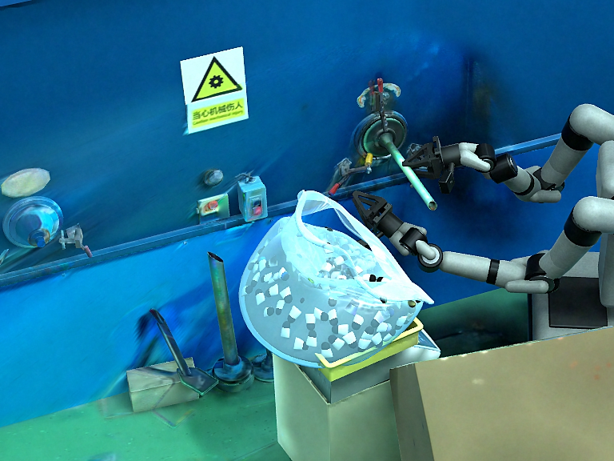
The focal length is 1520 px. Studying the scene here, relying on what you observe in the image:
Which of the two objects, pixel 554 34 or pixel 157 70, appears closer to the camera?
pixel 157 70

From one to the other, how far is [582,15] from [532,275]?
0.694m

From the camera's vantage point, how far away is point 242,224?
152.25 inches

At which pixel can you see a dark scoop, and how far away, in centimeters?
(185,375), 396.6 centimeters

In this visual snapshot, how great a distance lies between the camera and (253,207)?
380.0 centimetres

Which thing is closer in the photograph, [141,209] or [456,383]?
[456,383]

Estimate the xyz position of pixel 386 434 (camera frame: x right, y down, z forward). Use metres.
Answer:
(0.191, 0.489, 3.638)

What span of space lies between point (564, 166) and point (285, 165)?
727 millimetres

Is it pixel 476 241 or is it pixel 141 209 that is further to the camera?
pixel 476 241

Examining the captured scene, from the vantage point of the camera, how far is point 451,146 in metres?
3.734

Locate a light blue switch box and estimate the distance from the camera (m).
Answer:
(250, 191), 3.771 m

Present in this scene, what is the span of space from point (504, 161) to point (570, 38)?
41.0 cm

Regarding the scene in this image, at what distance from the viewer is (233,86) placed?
142.77 inches

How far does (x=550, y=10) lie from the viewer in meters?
3.836

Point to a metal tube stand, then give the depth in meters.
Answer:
(234, 366), 4.037 meters

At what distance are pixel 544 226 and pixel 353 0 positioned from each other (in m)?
1.009

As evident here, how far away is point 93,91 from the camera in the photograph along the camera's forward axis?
3.499 m

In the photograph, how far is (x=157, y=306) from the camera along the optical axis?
3.924 m

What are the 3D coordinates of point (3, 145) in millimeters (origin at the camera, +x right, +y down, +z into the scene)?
(-699, -196, 3498)

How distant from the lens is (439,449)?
3.156 meters
